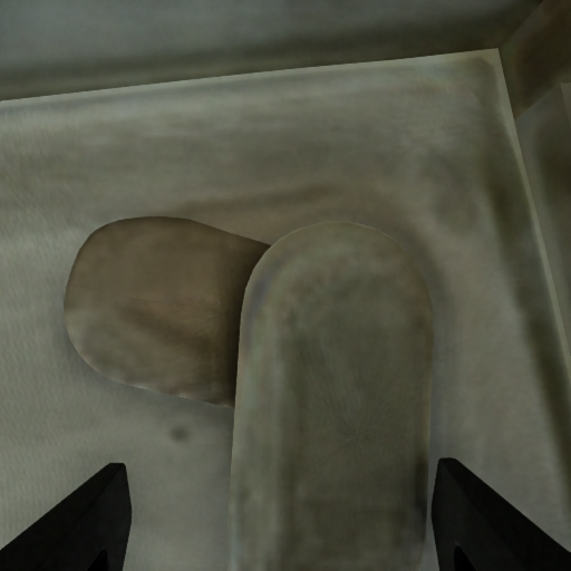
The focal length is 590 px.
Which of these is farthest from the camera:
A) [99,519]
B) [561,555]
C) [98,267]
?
[98,267]

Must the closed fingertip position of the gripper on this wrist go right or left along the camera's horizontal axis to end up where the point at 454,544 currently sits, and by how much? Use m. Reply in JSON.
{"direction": "right", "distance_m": 0.029}

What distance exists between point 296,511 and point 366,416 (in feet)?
0.066

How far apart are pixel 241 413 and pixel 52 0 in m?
0.070

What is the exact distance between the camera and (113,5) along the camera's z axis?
8.5 centimetres

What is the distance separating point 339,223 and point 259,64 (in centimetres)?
3.4

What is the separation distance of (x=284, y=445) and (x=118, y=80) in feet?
0.234

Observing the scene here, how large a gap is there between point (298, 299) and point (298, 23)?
0.152ft

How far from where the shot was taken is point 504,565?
0.076 meters

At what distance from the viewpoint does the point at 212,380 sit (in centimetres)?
11.6

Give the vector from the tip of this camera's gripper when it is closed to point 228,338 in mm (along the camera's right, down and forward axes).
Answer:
(-10, -27, 7)

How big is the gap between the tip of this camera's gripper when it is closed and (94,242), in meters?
0.059

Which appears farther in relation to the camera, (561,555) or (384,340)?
(384,340)

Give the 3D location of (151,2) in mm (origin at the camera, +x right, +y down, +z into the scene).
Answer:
(-20, -41, 86)

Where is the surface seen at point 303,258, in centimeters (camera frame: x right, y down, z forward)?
(0.3, -0.5, 10.2)

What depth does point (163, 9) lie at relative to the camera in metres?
0.088

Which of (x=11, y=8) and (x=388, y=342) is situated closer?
(x=11, y=8)

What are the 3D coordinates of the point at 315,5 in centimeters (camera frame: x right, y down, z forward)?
(0.5, -4.5, 9.4)

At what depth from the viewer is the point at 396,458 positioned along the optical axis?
0.107 metres

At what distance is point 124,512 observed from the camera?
4.27 inches

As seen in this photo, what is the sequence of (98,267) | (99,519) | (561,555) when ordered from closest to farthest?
(561,555) → (99,519) → (98,267)

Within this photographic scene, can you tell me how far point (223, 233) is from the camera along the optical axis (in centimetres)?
12.0

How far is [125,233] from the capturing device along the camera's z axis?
4.60 inches

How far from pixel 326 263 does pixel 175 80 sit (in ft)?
0.149

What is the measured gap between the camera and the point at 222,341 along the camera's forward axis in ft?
0.385

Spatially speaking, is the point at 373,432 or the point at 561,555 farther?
the point at 373,432
